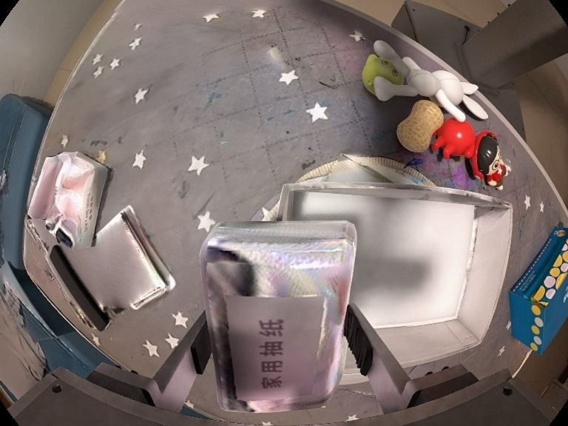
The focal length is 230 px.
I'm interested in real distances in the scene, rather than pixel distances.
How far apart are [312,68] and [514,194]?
14.99 inches

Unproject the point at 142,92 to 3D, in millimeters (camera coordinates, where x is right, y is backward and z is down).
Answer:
(-199, -256, -170)

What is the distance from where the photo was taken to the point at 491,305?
200 millimetres

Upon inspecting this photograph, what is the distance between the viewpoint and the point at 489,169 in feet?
0.716

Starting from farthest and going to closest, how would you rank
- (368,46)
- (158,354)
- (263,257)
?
(158,354)
(368,46)
(263,257)

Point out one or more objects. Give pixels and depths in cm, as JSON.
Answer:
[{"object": "white plush rabbit", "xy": [419, 80], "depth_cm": 19.1}, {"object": "tissue pack", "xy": [299, 361], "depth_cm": 10.5}, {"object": "black remote control", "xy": [93, 308], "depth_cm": 26.4}]

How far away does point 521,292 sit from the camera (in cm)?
23.7

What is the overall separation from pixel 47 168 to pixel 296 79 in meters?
0.349

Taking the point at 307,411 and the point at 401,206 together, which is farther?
the point at 307,411

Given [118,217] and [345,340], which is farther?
[118,217]

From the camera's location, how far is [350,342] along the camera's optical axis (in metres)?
0.120

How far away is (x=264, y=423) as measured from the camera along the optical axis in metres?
0.288

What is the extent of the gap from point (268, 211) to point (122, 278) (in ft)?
0.778

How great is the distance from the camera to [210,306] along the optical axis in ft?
0.324

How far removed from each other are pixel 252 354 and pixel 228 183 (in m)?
0.198

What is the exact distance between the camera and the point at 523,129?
1.764 ft

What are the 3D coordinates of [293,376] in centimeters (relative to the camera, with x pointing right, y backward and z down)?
(0.5, -10.7, 9.0)

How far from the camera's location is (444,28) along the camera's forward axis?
0.521 metres
